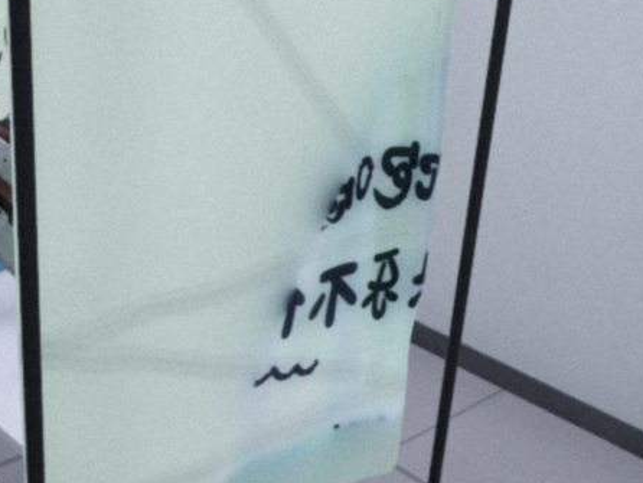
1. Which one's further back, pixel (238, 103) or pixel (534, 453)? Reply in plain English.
Pixel (534, 453), by depth.
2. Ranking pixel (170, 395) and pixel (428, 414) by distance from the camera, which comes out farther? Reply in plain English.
Pixel (428, 414), it's more distant.
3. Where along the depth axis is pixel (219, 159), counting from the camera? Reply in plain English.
Estimated at 146 cm.
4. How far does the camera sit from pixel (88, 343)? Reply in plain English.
141 cm from the camera.
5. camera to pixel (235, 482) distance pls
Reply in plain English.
The depth is 173 cm.
